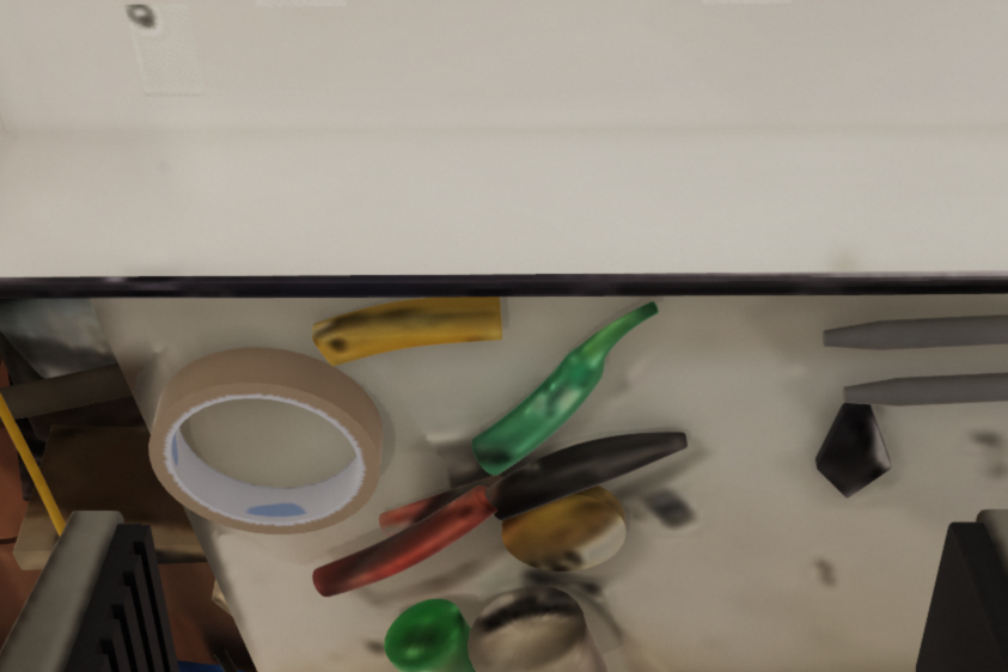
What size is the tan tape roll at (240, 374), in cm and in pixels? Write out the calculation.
Real span ~ 8.6 cm
Edges: (154, 418), (381, 463)
Span in the image = sqrt((381 - 154)**2 + (463 - 418)**2) = 231 px
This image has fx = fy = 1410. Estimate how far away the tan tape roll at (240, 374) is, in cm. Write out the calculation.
Distance = focal length * real span / span in the image = 1410 * 8.6 / 231 = 52.5 cm
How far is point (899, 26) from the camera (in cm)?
41.7
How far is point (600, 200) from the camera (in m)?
0.45
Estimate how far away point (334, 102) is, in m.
0.43
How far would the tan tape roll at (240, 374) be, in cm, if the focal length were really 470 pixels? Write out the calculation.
Distance = focal length * real span / span in the image = 470 * 8.6 / 231 = 17.5 cm
